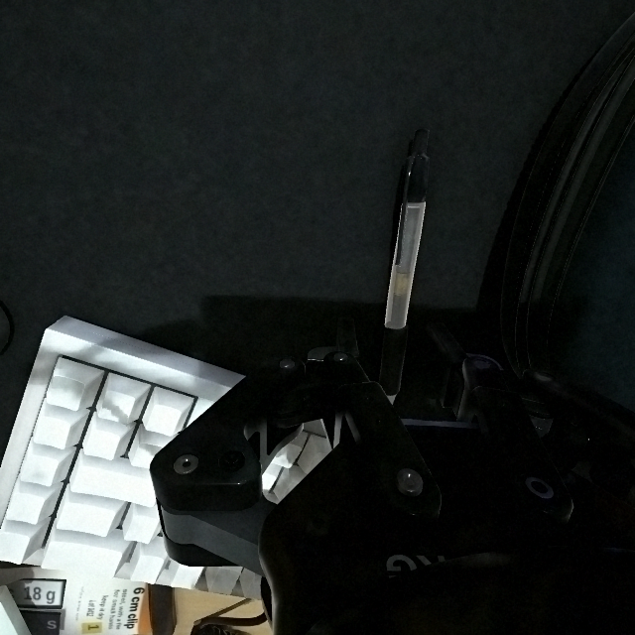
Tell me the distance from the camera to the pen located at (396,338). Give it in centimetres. 17.2 cm
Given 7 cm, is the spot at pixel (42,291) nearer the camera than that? nope
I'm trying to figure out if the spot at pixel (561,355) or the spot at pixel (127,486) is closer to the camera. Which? the spot at pixel (561,355)
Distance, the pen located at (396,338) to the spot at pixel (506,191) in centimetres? 8.4 cm
